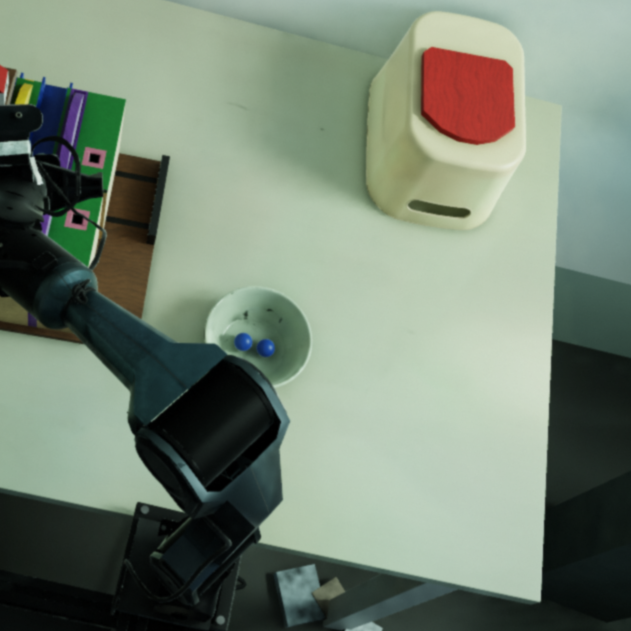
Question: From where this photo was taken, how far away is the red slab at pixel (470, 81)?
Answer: 1.28 meters.

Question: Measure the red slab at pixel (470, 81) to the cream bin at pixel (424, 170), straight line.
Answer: 0.13 meters.

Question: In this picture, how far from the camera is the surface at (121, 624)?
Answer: 1.07 meters.

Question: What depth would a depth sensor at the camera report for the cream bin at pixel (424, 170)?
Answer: 1.26 meters.

